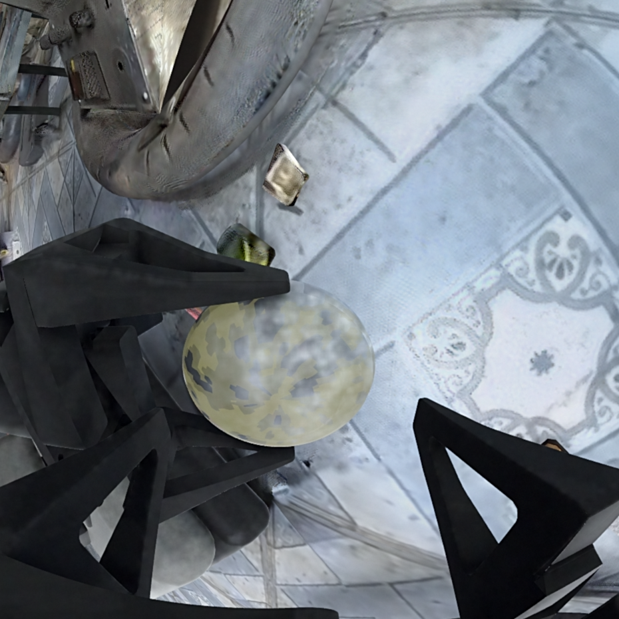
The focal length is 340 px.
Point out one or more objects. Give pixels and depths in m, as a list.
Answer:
- small beige block [285, 168]: 0.256 m
- round cover [319, 376]: 0.117 m
- dark grey tire [209, 120]: 0.228 m

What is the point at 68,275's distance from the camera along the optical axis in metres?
0.07

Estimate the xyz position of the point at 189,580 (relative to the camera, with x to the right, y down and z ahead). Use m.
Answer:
(-0.115, 0.264, 0.247)

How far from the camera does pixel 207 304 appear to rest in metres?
0.10

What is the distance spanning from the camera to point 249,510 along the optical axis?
31.3 cm

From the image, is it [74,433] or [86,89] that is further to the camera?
[86,89]

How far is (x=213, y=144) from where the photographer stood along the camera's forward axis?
249mm

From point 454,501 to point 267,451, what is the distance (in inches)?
3.24

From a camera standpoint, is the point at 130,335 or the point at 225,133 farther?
the point at 225,133

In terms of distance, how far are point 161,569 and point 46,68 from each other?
33.09 inches

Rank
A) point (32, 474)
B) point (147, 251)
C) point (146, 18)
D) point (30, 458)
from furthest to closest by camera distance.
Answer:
point (30, 458) → point (146, 18) → point (147, 251) → point (32, 474)

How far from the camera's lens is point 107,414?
0.492 ft

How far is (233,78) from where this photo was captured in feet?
0.67

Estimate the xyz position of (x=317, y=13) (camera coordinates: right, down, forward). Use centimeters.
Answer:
(0.8, -21.9, 18.8)

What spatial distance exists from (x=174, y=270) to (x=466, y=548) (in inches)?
4.82

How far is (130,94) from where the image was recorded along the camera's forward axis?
22.7 cm

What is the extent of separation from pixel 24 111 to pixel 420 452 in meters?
0.89

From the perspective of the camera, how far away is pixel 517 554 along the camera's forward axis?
53 mm
